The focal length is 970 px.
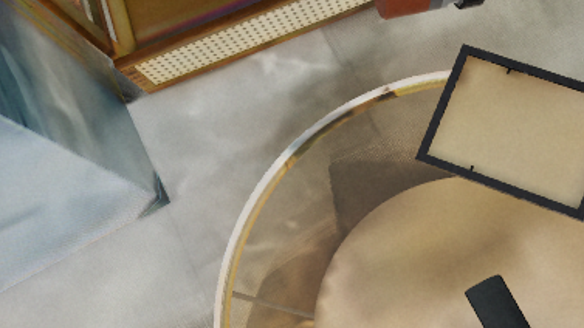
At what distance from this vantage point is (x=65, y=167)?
1.377 m

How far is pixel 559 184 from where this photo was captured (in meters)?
1.125

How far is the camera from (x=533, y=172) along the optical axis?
113.5 cm

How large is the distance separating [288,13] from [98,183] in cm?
41.5

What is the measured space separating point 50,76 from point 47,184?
161mm

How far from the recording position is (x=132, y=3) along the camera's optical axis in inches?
67.27

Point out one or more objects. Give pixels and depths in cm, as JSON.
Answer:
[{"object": "dark rectangular bar", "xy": [494, 299], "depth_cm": 110.6}]

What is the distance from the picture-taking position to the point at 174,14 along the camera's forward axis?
168.6cm

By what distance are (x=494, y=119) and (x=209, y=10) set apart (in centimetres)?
67.7

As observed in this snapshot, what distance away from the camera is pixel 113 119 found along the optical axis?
5.375 ft

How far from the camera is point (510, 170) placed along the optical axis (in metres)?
1.141

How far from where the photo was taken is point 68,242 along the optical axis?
5.466 ft

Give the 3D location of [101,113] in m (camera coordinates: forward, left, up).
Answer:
(1.583, 0.315, 0.083)

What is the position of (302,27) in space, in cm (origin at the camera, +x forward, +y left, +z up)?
(164.8, -1.8, 23.3)
